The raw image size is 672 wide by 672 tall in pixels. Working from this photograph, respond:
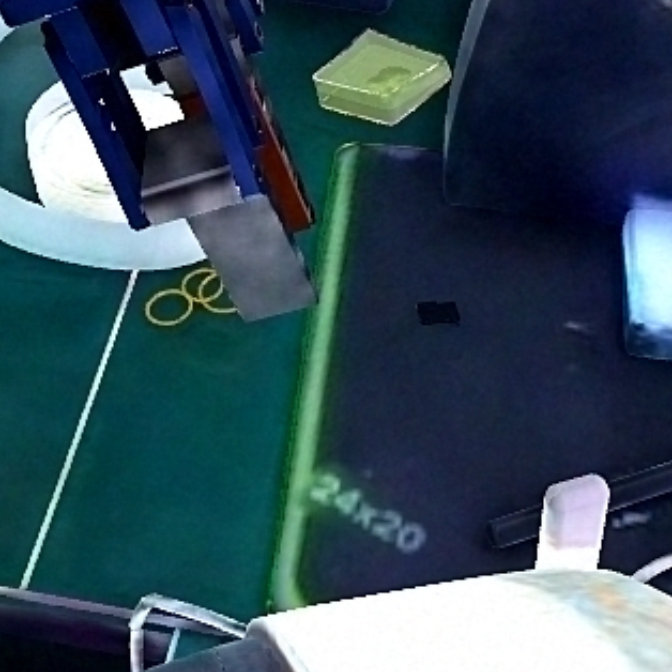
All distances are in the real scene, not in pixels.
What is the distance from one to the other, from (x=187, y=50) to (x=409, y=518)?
20.6 centimetres

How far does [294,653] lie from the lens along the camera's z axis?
186 mm

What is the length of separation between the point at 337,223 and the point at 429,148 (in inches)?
2.52

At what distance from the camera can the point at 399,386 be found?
0.447 m

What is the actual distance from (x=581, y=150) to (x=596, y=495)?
27.8 cm

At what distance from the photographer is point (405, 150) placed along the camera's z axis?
0.539 meters

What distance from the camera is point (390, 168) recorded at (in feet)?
1.741

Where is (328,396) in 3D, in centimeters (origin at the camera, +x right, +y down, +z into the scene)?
(-0.3, 2.2, 44.2)

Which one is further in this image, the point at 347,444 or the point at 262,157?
the point at 347,444

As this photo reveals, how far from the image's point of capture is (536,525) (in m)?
0.398

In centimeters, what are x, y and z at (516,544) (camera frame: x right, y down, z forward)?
(5.8, 6.7, 40.2)

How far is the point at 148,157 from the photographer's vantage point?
281 mm

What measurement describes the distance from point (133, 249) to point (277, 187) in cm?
15.3

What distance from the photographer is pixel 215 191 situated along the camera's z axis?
0.269 m

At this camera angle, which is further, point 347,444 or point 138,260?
point 138,260

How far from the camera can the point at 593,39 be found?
447 mm

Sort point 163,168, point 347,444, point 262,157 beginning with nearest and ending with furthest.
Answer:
point 163,168, point 262,157, point 347,444

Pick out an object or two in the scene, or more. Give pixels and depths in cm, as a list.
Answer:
- black pen (664,480): 41.1 cm
